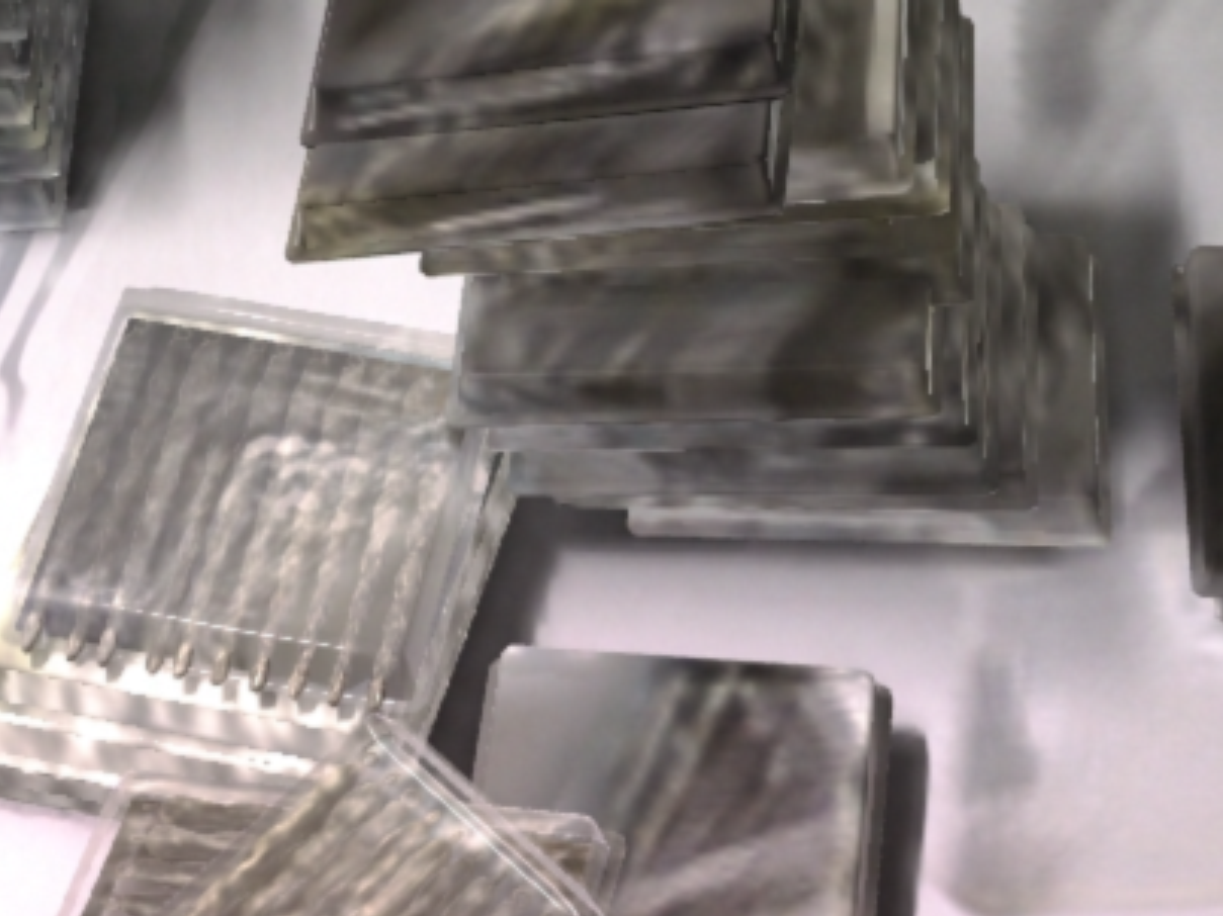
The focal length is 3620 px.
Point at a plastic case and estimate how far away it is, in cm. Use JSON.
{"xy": [347, 201], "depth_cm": 116.6}
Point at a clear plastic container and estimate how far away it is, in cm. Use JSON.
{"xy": [301, 535], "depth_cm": 124.8}
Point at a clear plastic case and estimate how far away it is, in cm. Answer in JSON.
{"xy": [784, 908], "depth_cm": 119.8}
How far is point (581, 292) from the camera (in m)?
1.276
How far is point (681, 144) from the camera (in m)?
1.154
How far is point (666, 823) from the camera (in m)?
1.218
